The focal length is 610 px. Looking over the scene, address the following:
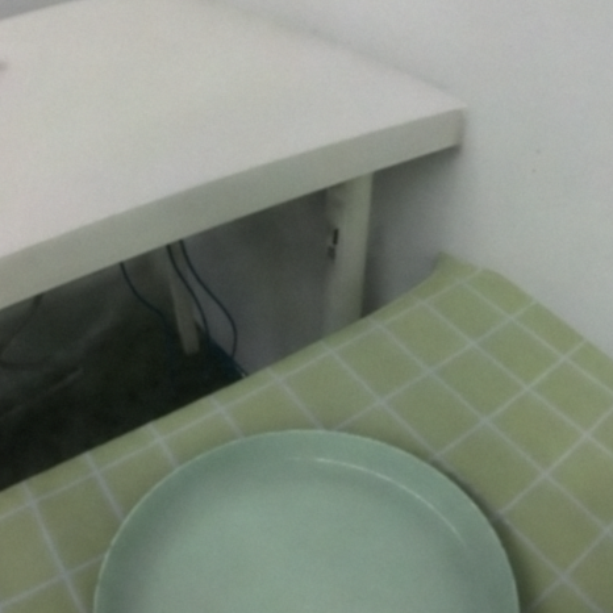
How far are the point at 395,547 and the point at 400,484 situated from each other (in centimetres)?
3.5

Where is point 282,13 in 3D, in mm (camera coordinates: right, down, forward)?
(-25, -311, 592)

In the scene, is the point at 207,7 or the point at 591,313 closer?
the point at 591,313

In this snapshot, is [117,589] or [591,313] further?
[591,313]

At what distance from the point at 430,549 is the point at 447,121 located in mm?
309

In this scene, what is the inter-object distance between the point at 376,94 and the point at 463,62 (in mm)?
72

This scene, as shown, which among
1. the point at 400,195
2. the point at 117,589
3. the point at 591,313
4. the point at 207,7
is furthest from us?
the point at 207,7

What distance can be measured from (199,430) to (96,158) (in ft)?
0.62

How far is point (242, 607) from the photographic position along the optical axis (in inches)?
9.81

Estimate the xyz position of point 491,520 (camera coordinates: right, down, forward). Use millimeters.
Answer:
(94, 109, 286)

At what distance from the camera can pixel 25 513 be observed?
282 millimetres

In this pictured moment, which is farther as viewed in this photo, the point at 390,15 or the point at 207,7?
the point at 207,7

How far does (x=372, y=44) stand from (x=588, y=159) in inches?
9.00

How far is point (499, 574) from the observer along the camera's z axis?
0.25m

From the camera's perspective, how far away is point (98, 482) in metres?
0.30

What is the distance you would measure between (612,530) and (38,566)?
293 mm

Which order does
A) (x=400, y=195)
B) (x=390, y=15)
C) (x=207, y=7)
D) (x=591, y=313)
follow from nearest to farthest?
(x=591, y=313), (x=390, y=15), (x=400, y=195), (x=207, y=7)

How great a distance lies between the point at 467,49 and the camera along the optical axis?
0.42 m

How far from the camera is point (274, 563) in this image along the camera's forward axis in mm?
266

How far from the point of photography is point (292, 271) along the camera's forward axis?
817 mm

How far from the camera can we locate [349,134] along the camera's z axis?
0.39m

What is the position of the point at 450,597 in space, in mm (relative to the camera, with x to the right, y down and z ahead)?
(67, 134, 252)

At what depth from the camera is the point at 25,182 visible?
0.35 m
